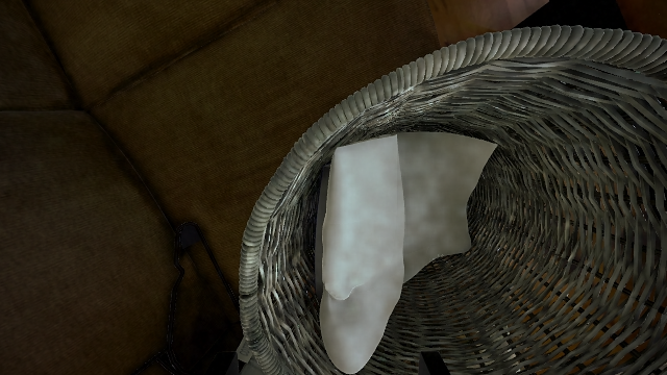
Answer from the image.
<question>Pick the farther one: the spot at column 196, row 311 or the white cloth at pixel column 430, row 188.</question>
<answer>The spot at column 196, row 311 is further.</answer>
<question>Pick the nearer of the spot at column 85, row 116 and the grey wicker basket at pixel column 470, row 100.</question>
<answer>The grey wicker basket at pixel column 470, row 100.</answer>
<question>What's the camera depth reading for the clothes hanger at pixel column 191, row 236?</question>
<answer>About 42.8 centimetres.</answer>
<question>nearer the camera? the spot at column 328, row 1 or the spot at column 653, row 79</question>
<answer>It's the spot at column 653, row 79.</answer>
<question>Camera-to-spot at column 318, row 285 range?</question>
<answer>19.9 centimetres, roughly.</answer>
